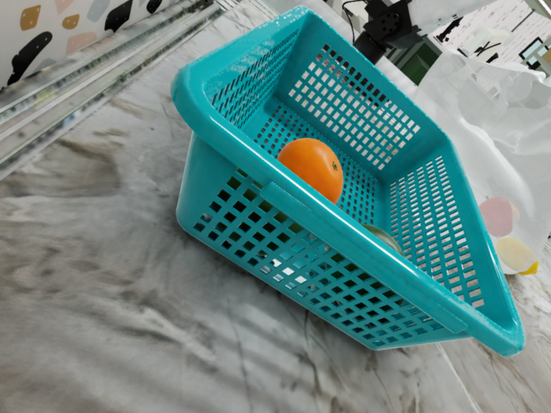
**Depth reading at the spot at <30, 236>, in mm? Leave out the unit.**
200

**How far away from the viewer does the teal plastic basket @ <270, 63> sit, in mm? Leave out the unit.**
340

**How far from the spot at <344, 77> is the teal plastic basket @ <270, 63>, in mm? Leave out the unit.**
447

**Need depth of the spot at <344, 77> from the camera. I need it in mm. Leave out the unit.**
739

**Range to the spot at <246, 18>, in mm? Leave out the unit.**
600

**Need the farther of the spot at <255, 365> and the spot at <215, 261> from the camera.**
spot at <215, 261>

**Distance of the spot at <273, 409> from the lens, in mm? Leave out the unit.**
208

